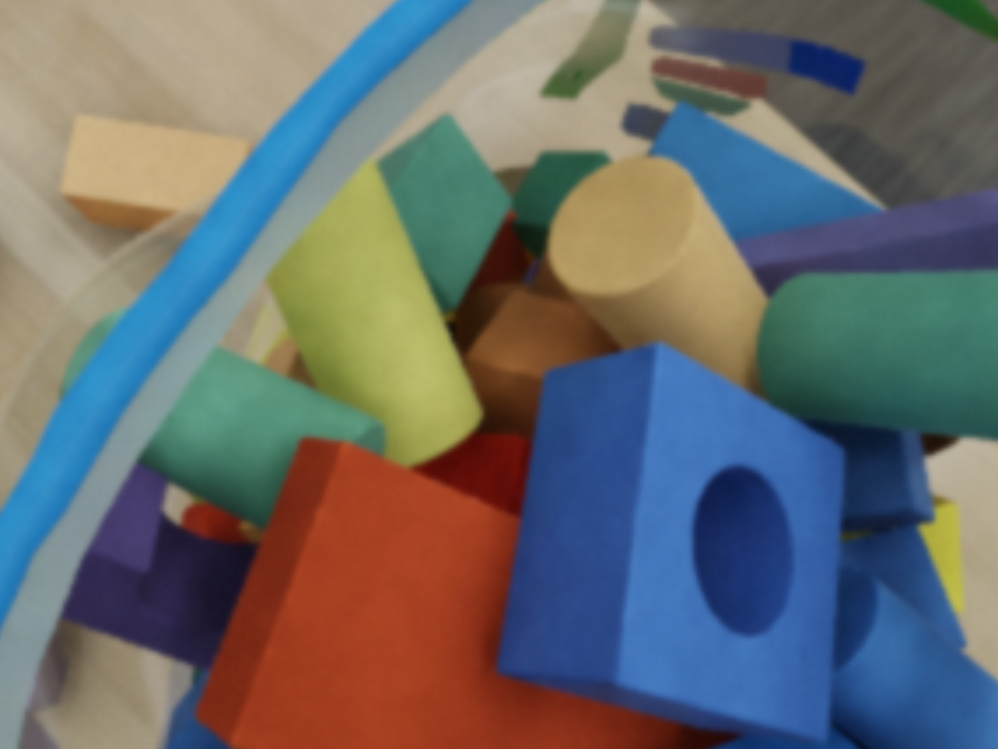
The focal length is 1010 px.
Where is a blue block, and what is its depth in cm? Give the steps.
Pixel: (663, 565)
Opposite edges: (658, 717), (715, 374)
Span in the image = sqrt((715 - 658)**2 + (717 - 374)**2) = 348 px
Real span ~ 7.7 cm
Depth = focal length * real span / span in the image = 1010 * 7.7 / 348 = 22.3 cm
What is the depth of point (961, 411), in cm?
22.5
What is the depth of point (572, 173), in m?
0.349
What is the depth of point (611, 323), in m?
0.251
